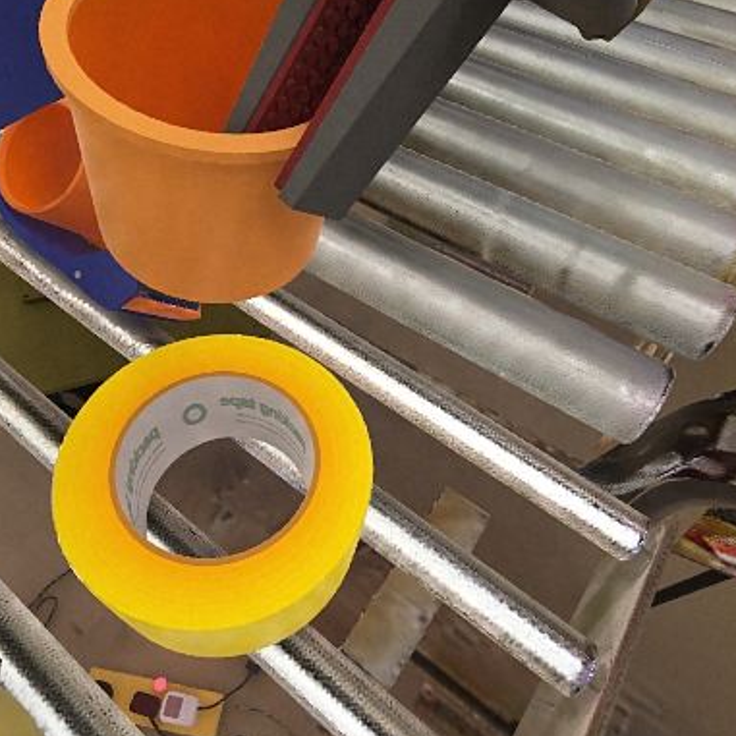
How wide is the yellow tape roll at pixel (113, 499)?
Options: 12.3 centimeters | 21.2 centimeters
12.3 centimeters
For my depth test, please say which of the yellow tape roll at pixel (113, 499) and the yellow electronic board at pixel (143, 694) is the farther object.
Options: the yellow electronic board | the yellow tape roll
the yellow electronic board
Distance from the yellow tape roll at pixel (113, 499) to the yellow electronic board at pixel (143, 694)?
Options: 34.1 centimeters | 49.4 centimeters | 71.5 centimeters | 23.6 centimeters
71.5 centimeters
